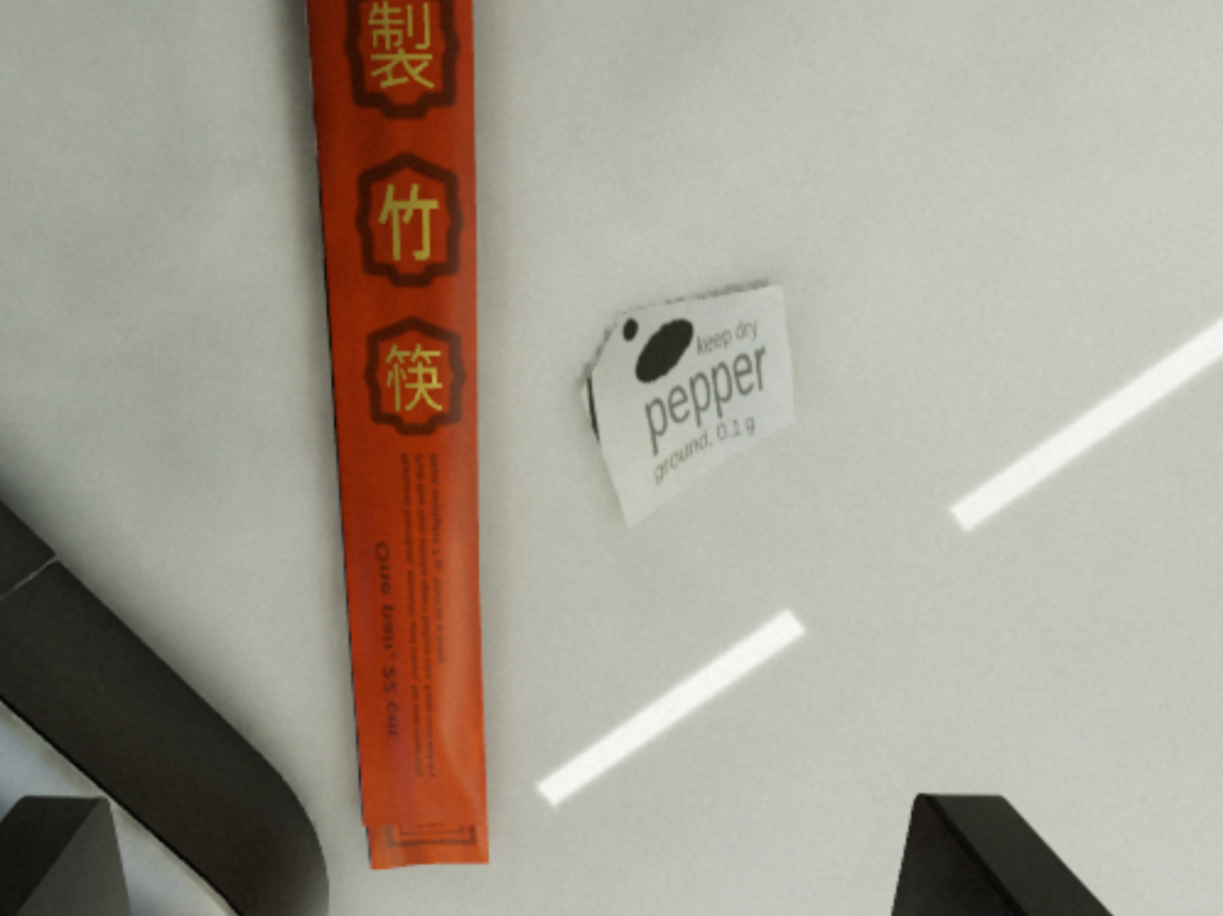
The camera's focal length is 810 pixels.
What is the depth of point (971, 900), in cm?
6.3
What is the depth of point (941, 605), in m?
0.17
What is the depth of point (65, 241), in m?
0.15
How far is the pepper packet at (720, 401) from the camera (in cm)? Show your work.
True size ≈ 3.9 cm
Edge pixels: (592, 425), (793, 389)
Size in the image = √((793 - 592)² + (425 - 389)²) = 204 px
Depth = focal length × true size / size in the image = 810 × 3.9 / 204 = 15.5 cm
